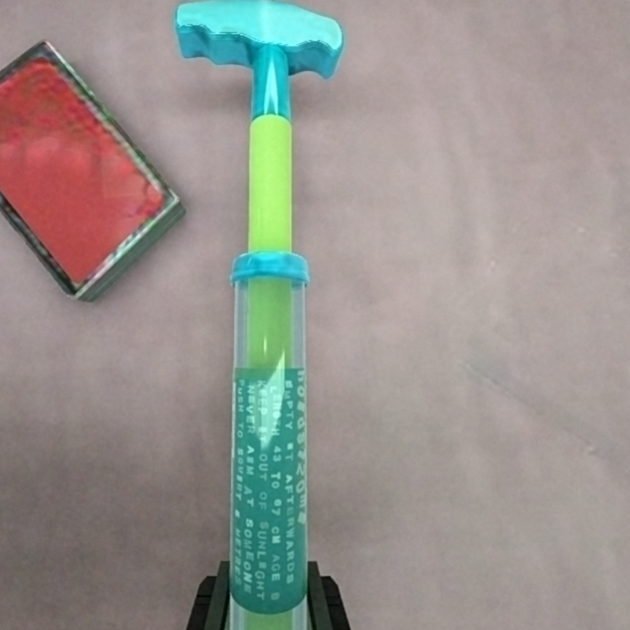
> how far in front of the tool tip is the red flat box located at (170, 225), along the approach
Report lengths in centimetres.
Around 4.7 centimetres
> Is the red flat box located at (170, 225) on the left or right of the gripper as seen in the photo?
Left
